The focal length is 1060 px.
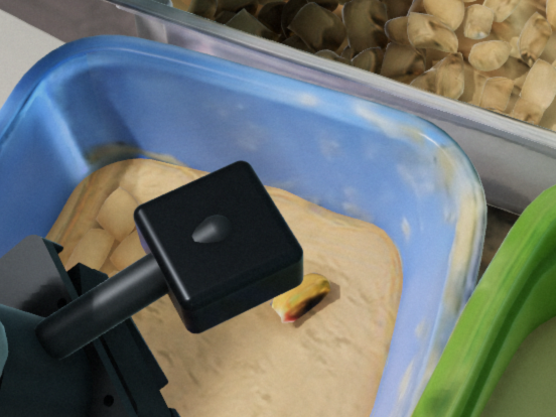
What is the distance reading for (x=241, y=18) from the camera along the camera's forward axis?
28.32 inches

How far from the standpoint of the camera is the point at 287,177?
645 mm

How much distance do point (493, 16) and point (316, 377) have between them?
0.259 metres

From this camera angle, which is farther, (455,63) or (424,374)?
(455,63)

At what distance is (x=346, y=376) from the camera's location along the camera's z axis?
60.3cm

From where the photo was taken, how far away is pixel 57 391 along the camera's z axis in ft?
1.079

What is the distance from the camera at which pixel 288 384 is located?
23.56 inches

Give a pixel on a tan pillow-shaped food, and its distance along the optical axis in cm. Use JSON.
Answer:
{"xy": [118, 222], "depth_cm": 63.7}

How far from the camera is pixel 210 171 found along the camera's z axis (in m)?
0.663

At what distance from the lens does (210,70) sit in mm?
611

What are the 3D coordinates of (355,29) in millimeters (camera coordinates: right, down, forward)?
(50, -116, 702)

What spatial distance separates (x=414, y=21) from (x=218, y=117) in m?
0.147

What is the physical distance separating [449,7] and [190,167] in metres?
0.191

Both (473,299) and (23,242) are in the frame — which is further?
(473,299)

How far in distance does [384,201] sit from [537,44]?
15.6 cm

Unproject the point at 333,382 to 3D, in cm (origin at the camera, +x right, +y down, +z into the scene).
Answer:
(3.2, 9.9, 60.1)

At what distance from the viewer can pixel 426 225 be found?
607mm

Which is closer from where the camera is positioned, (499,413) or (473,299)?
(473,299)
